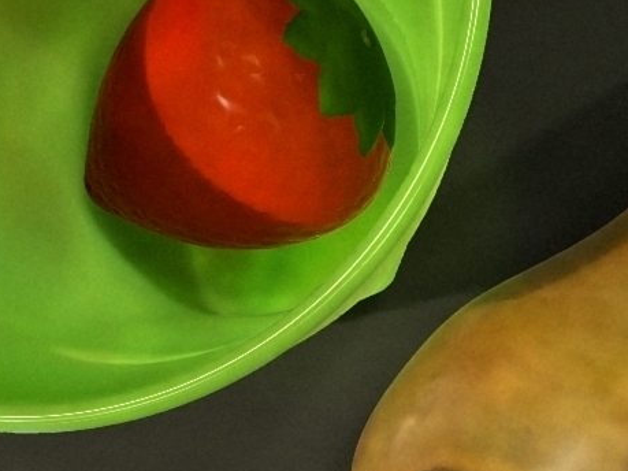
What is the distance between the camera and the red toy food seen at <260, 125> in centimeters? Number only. 19.4
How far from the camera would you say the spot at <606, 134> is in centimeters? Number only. 23.3
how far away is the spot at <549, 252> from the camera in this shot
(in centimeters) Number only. 23.3
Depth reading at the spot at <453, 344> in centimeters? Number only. 18.6
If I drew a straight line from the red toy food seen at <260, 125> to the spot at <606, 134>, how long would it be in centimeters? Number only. 6.9
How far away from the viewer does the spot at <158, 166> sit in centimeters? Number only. 20.3
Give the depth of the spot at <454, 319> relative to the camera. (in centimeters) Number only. 19.2
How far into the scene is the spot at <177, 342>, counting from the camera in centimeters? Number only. 18.7
